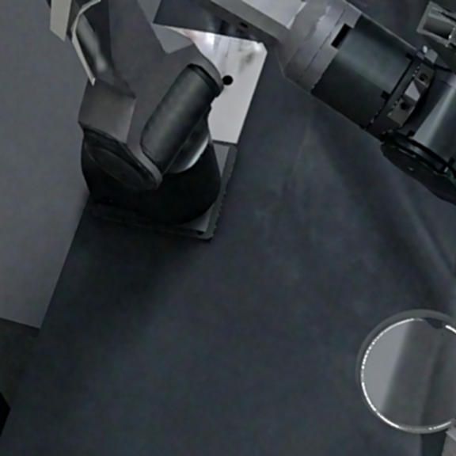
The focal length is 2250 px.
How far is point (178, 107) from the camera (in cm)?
156.6
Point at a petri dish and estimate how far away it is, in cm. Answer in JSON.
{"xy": [408, 351], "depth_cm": 165.8}
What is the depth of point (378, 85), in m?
1.299
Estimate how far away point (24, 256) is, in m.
1.697
